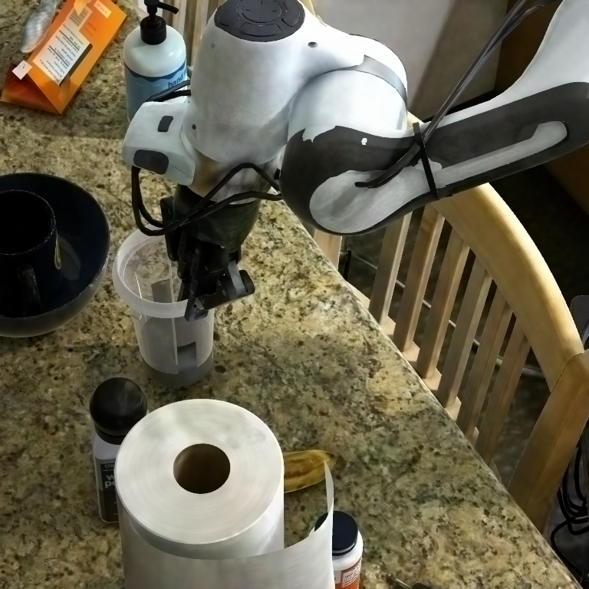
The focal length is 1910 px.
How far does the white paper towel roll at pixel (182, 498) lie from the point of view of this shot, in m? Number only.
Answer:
1.51
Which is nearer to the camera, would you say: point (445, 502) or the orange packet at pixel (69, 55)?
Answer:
point (445, 502)
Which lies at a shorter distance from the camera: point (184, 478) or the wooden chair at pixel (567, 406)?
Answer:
point (184, 478)
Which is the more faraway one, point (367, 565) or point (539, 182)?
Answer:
point (539, 182)
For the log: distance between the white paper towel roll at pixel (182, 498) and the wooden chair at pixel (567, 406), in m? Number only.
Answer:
0.52
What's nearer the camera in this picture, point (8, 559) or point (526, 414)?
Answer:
point (8, 559)
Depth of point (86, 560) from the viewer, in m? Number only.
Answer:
1.79
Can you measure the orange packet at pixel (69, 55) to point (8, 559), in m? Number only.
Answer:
0.63
